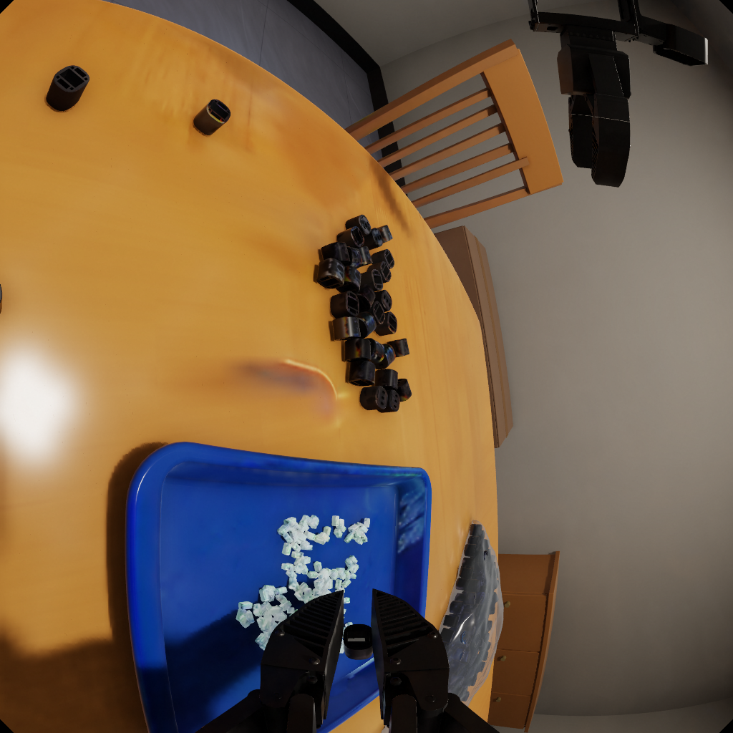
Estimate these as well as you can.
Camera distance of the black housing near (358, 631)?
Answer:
136 millimetres
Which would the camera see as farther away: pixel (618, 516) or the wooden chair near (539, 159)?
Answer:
pixel (618, 516)
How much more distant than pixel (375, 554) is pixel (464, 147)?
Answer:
510 millimetres
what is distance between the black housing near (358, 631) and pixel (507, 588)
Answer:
1734 millimetres
